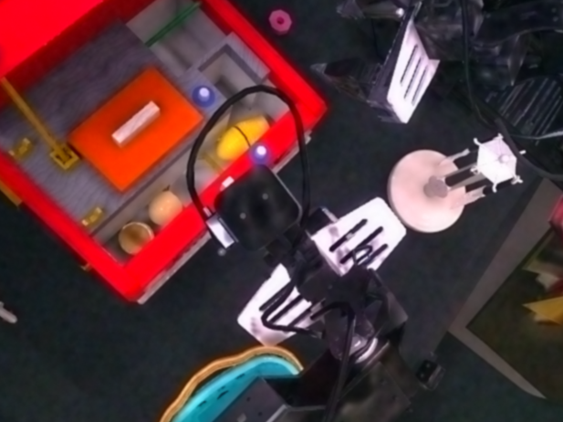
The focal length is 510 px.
(1) To grasp the cover at pixel <104, 140>, what opening width is needed?
Solution: 8.1 centimetres
(2) Which of the toy kitchen utensil at pixel <445, 183> and the cover at pixel <104, 140> is at the front, depth-wise?
Solution: the cover
(3) How long is the cover at pixel <104, 140> in reality?
Solution: 12.1 centimetres
